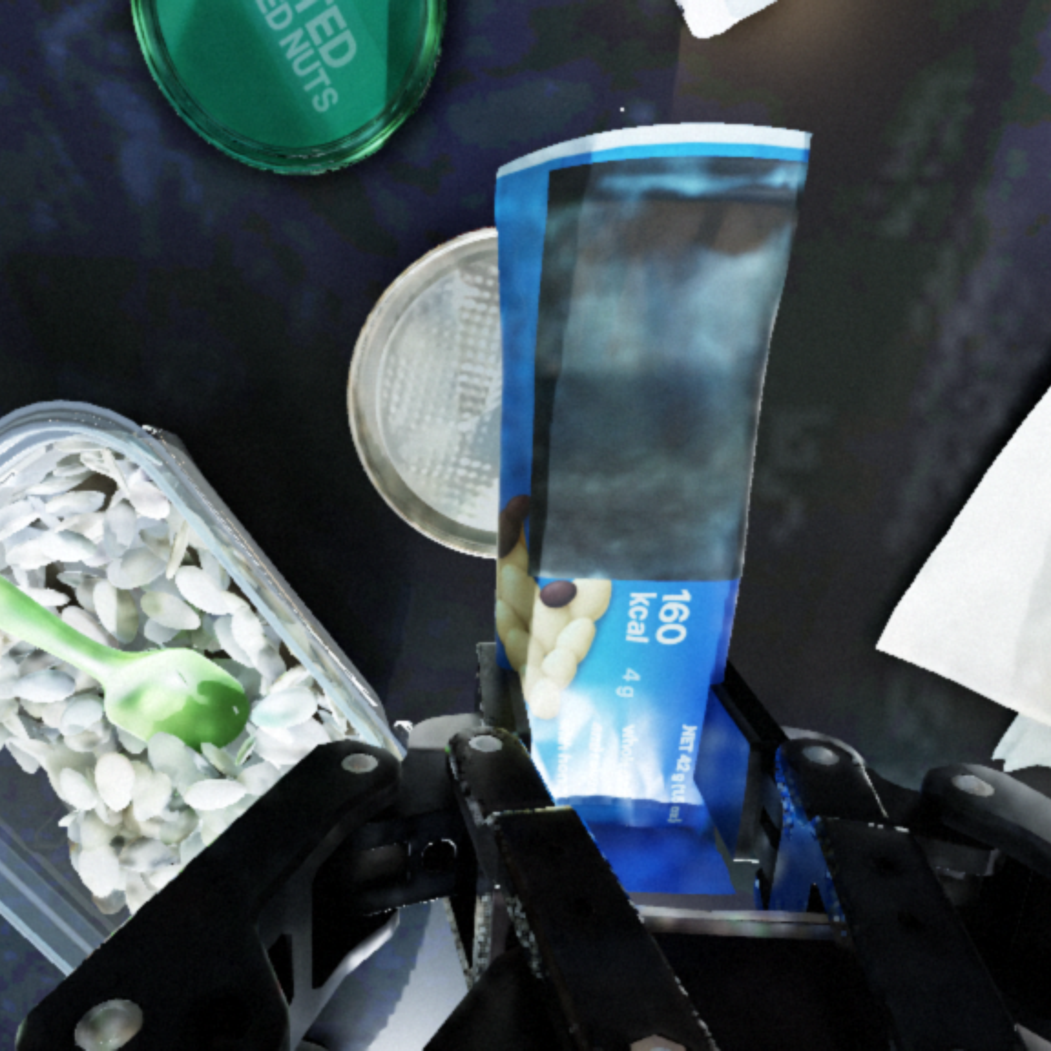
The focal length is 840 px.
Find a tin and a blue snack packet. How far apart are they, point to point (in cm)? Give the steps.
Tin: at (384, 475), depth ~ 22.4 cm
Blue snack packet: at (584, 524), depth ~ 14.1 cm
Offset across the image ~ 4.1 cm
Depth offset = 22.4 - 14.1 = 8.3 cm
Distance = sqrt(offset across the image**2 + depth offset**2) = sqrt(4.1**2 + 8.3**2) = 9.3 cm
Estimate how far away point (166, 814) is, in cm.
27.7
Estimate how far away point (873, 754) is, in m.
0.321
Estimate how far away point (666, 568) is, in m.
0.143
